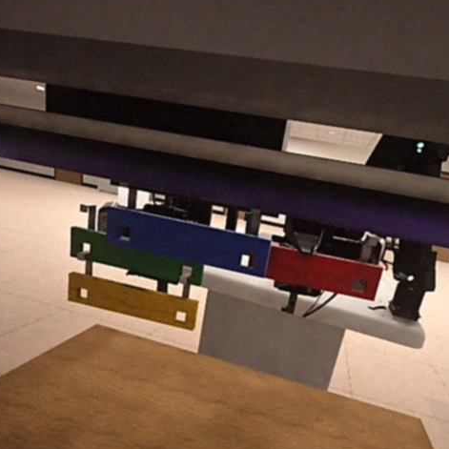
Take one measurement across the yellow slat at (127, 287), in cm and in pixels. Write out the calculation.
Actual span ~ 16.0 cm
Edges: (68, 274), (198, 303)
Span in pixels = sqrt((198 - 68)**2 + (303 - 274)**2) = 133 px
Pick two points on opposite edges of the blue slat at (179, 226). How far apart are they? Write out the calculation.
Actual span ~ 15.9 cm
Edges: (107, 210), (270, 246)
Span in pixels = sqrt((270 - 107)**2 + (246 - 210)**2) = 167 px
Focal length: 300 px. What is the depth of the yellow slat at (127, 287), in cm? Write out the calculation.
Depth = focal length * actual span / span in pixels = 300 * 16.0 / 133 = 36.1 cm
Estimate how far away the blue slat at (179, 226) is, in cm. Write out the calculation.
Depth = focal length * actual span / span in pixels = 300 * 15.9 / 167 = 28.6 cm
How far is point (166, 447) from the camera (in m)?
0.371
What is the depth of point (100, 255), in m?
0.345
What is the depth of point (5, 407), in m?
0.383
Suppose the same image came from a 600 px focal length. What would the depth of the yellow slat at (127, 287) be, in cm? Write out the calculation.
Depth = focal length * actual span / span in pixels = 600 * 16.0 / 133 = 72.2 cm
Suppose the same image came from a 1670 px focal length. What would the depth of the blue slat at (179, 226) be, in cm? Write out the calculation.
Depth = focal length * actual span / span in pixels = 1670 * 15.9 / 167 = 159.0 cm
